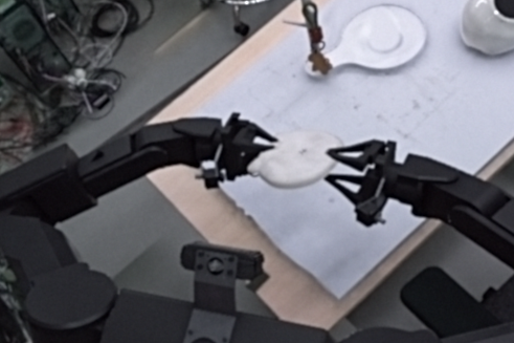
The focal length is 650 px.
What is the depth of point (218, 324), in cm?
74.8
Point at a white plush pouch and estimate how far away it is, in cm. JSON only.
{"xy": [309, 155], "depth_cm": 101.1}
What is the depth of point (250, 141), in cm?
105.9
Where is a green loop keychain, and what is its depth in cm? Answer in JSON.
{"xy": [315, 36], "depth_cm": 123.7}
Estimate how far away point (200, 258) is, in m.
0.746
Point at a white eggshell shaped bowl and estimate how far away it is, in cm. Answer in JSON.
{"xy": [500, 15], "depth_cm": 120.1}
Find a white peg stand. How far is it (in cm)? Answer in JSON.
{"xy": [379, 28], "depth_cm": 134.8}
